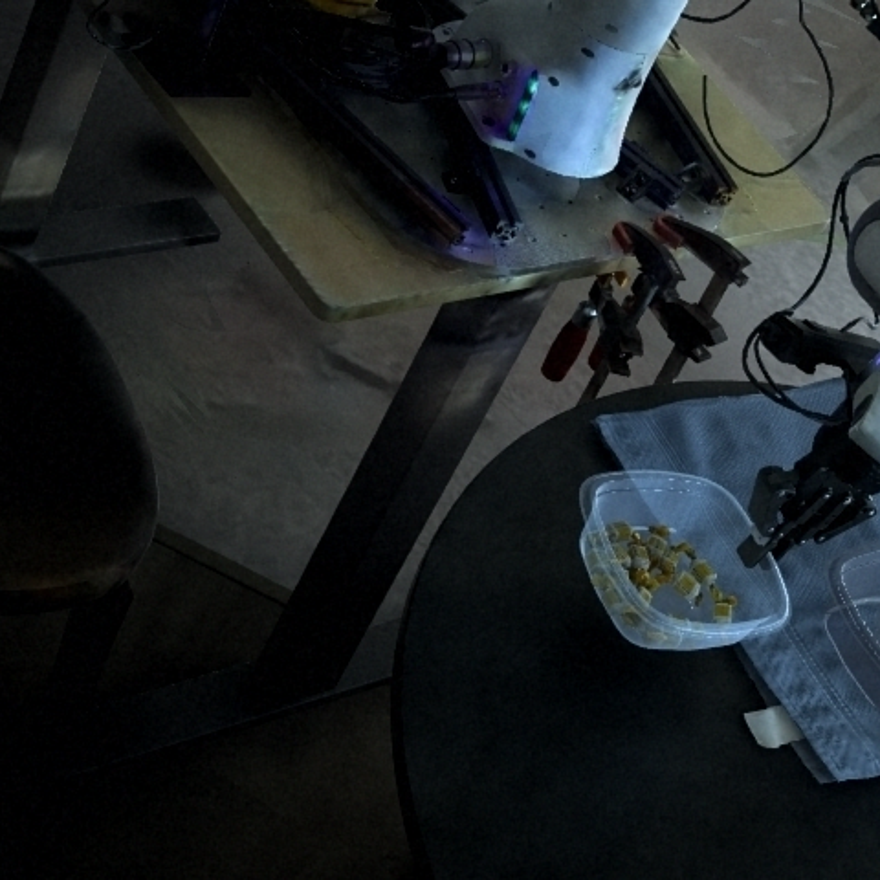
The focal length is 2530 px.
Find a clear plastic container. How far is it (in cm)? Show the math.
Position in the image: (646, 499)
Edges: (658, 469), (703, 648)
Size in pixels = √((703 - 658)² + (648 - 469)²) = 185 px
Physical size ≈ 16.1 cm
Distance = focal length × physical size / size in pixels = 2530 × 16.1 / 185 = 220.2 cm
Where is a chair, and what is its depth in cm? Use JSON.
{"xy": [50, 440], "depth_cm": 235.2}
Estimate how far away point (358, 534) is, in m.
2.721
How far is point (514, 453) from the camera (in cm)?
219.8
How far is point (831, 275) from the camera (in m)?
4.041
